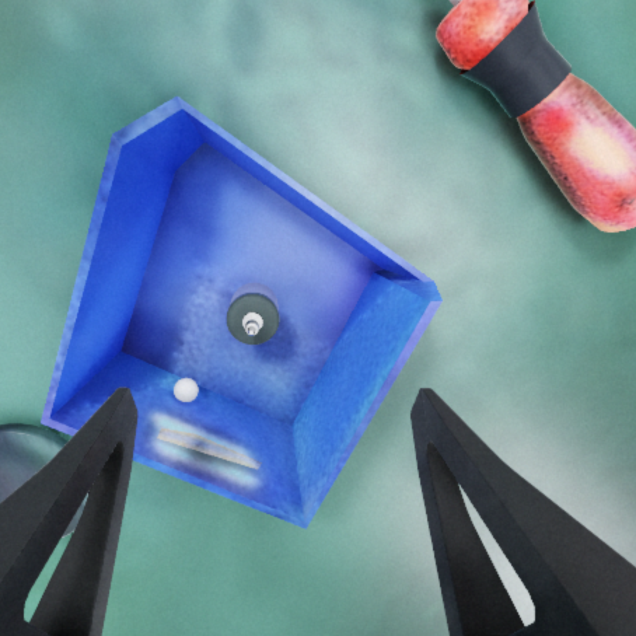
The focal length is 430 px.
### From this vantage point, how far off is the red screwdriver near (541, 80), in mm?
157 millimeters.

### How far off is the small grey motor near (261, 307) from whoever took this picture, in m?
0.165 meters.

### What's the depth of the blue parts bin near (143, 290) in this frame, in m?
0.181 meters.

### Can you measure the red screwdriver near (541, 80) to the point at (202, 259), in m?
0.139 meters.

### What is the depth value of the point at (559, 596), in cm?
7.4 centimeters.

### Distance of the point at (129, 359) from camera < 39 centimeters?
Yes.

